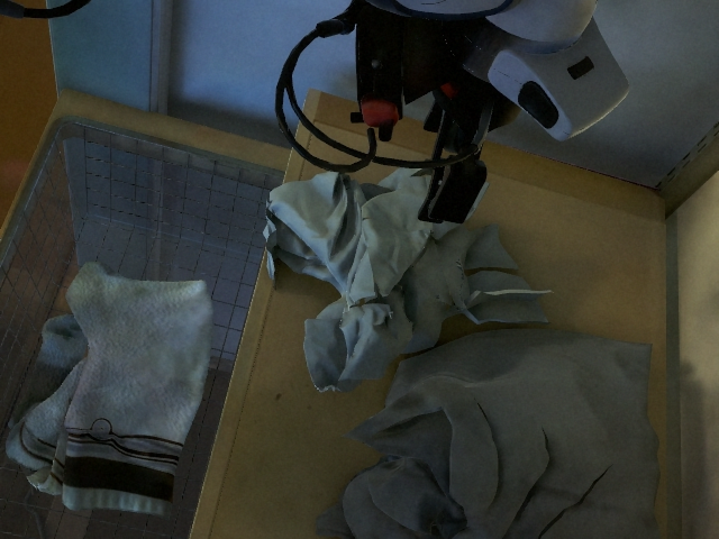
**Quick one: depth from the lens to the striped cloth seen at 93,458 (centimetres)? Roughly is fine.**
100

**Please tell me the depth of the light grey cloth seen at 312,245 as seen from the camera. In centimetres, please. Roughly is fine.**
78

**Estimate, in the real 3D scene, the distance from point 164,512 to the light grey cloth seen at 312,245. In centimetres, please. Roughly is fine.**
43

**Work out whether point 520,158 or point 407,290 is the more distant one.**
point 520,158

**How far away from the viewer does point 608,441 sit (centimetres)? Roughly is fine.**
78

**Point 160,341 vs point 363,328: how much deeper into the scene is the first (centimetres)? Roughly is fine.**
34

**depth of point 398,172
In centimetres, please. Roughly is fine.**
87

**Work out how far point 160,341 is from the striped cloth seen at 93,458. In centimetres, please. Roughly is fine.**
17

